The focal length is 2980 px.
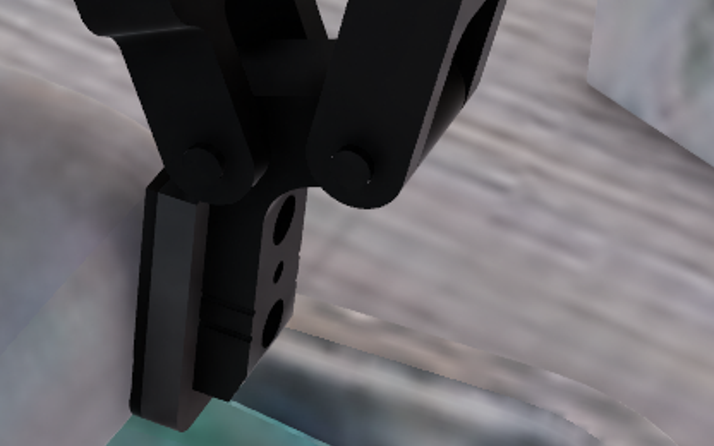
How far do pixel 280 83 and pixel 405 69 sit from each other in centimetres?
2.3

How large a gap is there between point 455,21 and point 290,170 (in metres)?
0.035

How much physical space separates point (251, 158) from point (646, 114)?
237mm

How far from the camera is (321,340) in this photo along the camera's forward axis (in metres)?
0.478

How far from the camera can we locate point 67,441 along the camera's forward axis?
0.354m

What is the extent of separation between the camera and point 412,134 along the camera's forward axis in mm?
328

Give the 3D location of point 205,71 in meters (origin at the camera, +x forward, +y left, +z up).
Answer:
(0.335, 0.017, 0.017)

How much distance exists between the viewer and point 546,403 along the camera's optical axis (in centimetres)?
46.8

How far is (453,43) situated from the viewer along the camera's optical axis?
0.323 metres

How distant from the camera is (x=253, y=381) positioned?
1.584ft

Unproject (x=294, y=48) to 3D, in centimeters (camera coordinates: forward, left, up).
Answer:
(35.0, 0.7, 2.0)

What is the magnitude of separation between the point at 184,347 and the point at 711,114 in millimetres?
213

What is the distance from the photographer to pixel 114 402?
36.3 centimetres

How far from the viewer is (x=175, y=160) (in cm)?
34.4

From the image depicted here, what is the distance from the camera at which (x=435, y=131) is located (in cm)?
33.9

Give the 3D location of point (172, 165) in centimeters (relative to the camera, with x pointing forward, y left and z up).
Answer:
(34.4, 2.1, 0.7)
